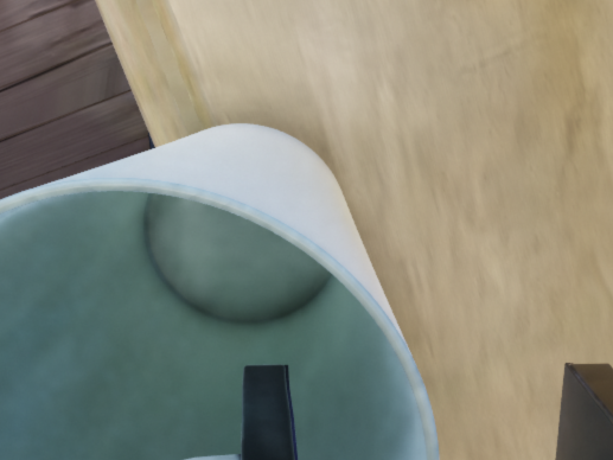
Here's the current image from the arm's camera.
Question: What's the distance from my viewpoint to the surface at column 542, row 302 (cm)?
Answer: approx. 27.5 cm

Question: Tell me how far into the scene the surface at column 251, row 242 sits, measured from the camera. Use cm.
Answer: approx. 27.1 cm

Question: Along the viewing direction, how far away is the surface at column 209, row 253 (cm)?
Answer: approx. 27.3 cm

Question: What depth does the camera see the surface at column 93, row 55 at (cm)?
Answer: approx. 118.0 cm

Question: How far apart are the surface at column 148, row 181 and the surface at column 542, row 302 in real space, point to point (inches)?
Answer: approx. 6.4 in

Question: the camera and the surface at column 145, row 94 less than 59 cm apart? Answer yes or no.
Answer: yes

